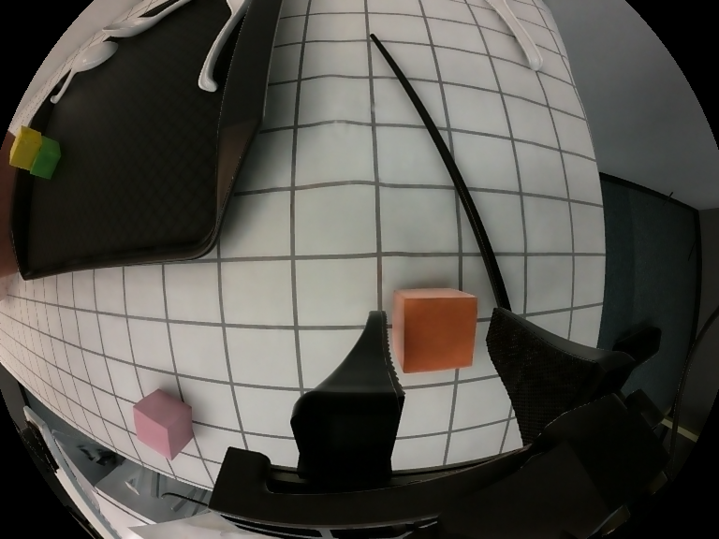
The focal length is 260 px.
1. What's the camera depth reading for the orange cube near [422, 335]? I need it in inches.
About 4.3 inches.
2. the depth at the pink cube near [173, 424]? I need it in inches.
About 4.7 inches.
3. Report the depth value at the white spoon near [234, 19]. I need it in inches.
About 4.7 inches.
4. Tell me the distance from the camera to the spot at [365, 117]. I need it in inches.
About 5.5 inches.
